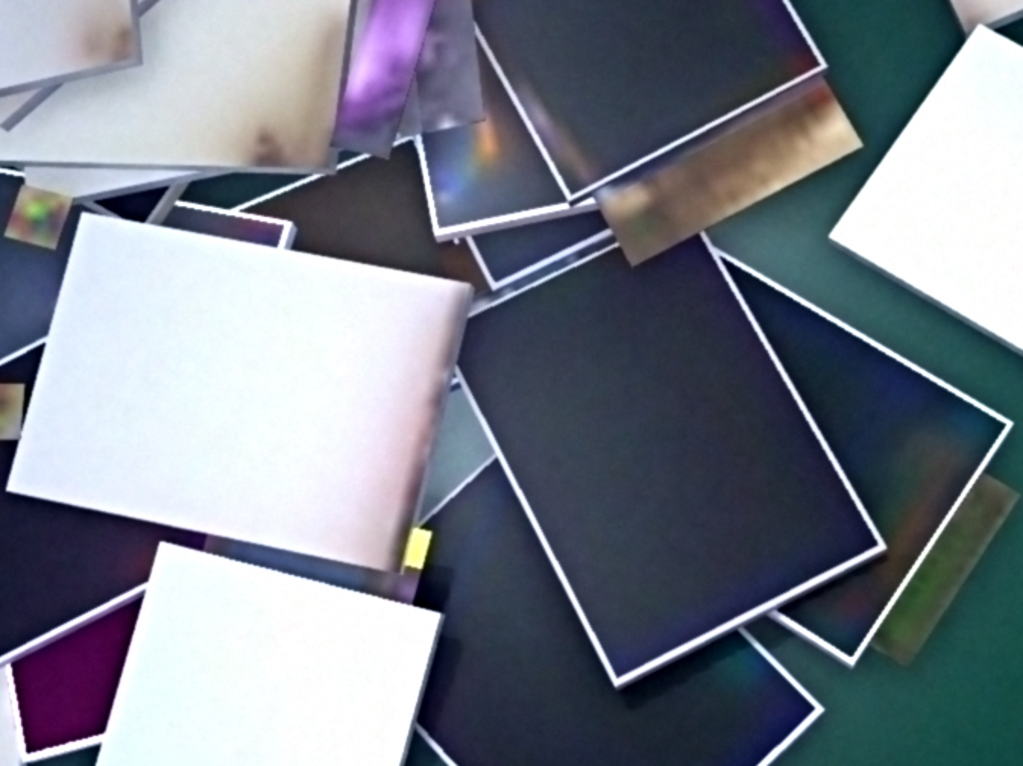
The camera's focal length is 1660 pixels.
Question: Across, is the white panel at (x=305, y=433) bigger than 3 cm? Return a boolean.
Answer: True

Question: How far does the camera sit from the white panel at (x=305, y=433)?
Answer: ~24.5 cm.

